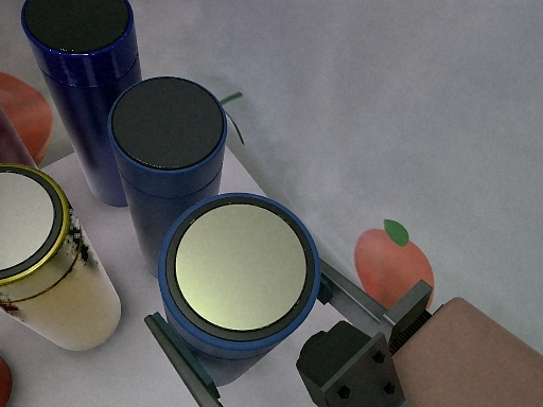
Q: Is it more than 160 millimeters from the camera to the thermos at x=54, y=311? True or false?
A: true
Q: Say the depth of the blue cylinder at x=171, y=148. Tell me briefly.
A: 249 millimeters from the camera.
Q: From the camera, how far is the point at x=197, y=219? Tell me briefly.
A: Estimated at 185 millimeters.
Q: Tell me the distance from the viewpoint to the point at x=175, y=74. Tell me briefly.
A: I'd estimate 544 millimeters.
